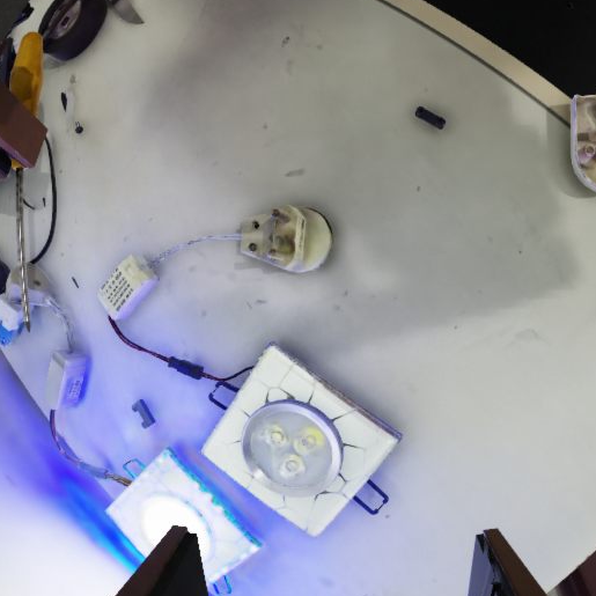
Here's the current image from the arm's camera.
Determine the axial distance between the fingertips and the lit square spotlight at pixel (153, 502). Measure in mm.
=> 136 millimeters
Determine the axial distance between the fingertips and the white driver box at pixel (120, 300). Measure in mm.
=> 144 millimeters
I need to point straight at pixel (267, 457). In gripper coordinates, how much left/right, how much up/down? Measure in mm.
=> left by 39 millimeters and down by 22 millimeters
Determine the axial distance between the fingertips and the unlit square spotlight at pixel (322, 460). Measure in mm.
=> 116 millimeters
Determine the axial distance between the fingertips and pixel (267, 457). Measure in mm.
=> 122 millimeters
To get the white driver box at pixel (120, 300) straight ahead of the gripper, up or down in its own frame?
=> up
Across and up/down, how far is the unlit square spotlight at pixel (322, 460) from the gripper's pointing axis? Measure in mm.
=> left by 9 millimeters and down by 19 millimeters
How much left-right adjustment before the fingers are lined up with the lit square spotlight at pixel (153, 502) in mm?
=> left by 119 millimeters
